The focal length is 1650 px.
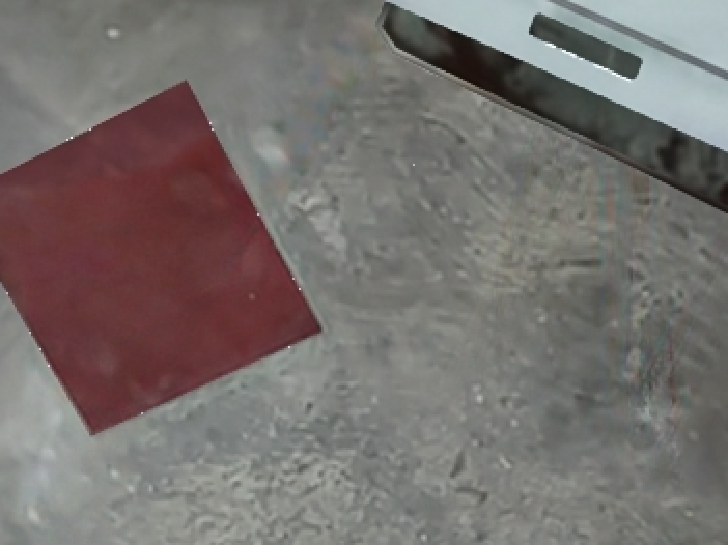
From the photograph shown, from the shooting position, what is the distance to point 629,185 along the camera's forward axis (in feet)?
4.284

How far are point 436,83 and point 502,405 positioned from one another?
10.79 inches

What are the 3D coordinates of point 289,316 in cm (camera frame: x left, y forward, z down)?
(6.2, 139.0, 3.7)

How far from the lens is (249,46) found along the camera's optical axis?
133.4 centimetres

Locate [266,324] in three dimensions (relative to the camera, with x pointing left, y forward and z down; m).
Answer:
(0.082, 1.396, 0.044)

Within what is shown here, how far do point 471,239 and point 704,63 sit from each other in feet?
3.845

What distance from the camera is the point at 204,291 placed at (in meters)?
1.399

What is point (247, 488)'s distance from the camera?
1441mm

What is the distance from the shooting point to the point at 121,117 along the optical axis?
4.498 ft

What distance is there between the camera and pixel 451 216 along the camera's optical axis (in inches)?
52.77

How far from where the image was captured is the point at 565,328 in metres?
1.348

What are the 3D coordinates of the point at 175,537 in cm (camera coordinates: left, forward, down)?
(16.7, 146.7, 23.5)

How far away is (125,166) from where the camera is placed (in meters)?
1.382

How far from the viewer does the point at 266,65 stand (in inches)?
52.57
